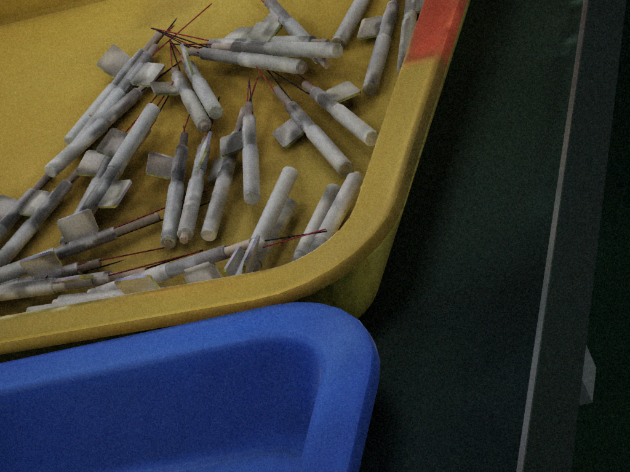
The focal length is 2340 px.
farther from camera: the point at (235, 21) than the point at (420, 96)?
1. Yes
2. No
1. Yes
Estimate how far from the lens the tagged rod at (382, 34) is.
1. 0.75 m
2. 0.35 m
1. 0.75 m
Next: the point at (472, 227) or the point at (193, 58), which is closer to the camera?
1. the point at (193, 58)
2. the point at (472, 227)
2. the point at (472, 227)
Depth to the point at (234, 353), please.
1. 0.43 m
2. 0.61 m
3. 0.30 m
2. 0.61 m
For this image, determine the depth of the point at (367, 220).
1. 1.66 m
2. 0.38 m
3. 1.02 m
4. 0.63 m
4. 0.63 m
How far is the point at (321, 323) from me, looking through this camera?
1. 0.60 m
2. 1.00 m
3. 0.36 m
1. 0.60 m
